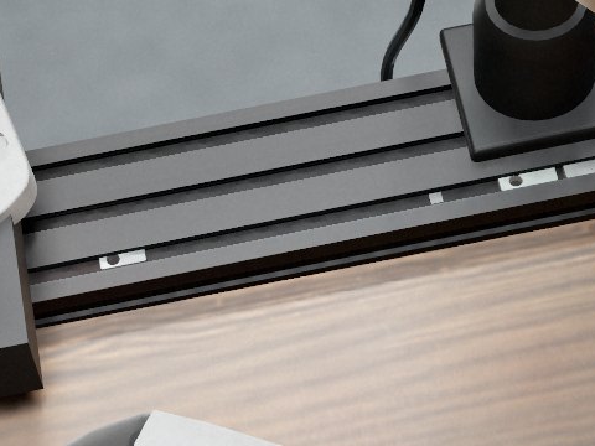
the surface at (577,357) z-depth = 70.3 centimetres.
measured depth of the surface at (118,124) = 168.6 centimetres.
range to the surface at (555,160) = 72.6 centimetres.
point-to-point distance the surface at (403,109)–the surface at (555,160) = 5.4 centimetres.
